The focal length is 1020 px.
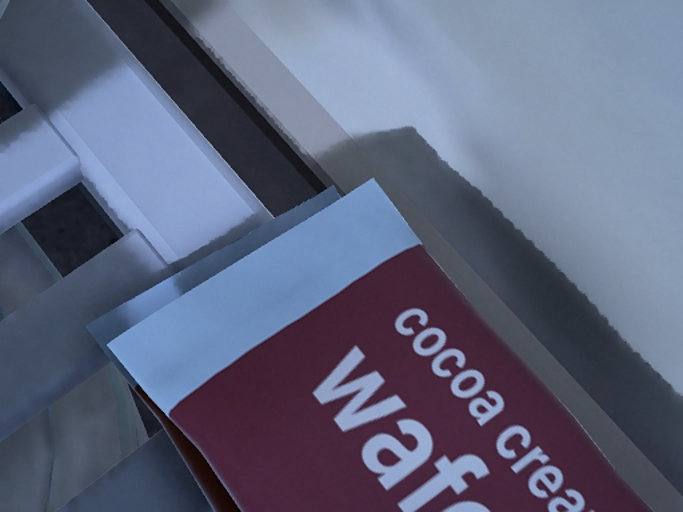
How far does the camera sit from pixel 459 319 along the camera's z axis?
18.1 centimetres

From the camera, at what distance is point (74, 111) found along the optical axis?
0.810 ft

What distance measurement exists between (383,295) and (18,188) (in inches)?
4.03

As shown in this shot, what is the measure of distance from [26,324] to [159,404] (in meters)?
0.058

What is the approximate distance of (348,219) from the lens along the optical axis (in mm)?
199

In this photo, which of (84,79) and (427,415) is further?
(84,79)

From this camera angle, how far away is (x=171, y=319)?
189 mm

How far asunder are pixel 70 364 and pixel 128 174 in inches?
1.89

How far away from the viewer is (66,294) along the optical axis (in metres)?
0.229

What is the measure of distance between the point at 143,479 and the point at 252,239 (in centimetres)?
5.6

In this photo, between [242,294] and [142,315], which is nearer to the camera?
[242,294]

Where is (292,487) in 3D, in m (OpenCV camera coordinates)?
(-0.008, 0.038, 0.167)

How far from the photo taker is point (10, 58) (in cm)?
25.3

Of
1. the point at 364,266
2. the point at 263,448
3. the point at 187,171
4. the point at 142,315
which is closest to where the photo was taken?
the point at 263,448

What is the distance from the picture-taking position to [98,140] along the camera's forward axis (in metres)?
0.244

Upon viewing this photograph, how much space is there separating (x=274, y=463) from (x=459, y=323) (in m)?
0.041

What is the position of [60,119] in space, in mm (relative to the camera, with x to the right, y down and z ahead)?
(-68, -33, 246)

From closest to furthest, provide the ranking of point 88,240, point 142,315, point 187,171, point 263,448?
1. point 263,448
2. point 142,315
3. point 187,171
4. point 88,240

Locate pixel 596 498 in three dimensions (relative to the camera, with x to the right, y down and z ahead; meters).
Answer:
(0.042, 0.040, 0.167)

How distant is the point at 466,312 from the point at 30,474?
0.438 ft

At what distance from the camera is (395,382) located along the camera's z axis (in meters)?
0.175

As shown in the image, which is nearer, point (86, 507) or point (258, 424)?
point (258, 424)

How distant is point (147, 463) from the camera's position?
0.702 feet
